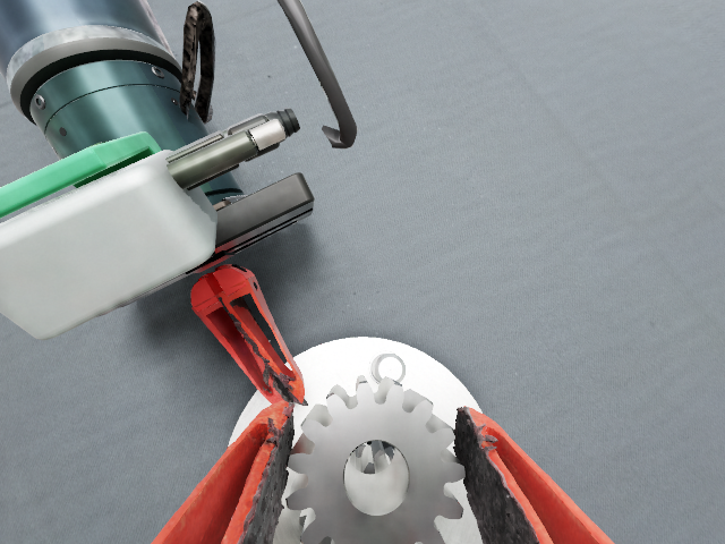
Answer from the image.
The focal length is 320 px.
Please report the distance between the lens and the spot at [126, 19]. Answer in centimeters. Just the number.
12.3
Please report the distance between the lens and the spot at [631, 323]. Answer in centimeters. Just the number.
18.8
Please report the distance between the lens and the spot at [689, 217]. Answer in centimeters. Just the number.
20.6
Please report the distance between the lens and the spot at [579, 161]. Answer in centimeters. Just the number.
21.5
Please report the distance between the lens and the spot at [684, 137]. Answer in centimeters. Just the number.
22.1
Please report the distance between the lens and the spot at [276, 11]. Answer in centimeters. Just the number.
24.3
